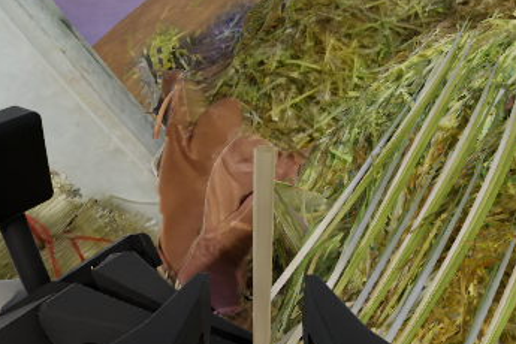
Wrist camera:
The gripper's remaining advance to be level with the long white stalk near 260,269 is 0.5cm.
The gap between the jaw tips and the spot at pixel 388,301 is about 25.4cm.
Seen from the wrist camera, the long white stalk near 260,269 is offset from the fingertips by 0.1cm right.
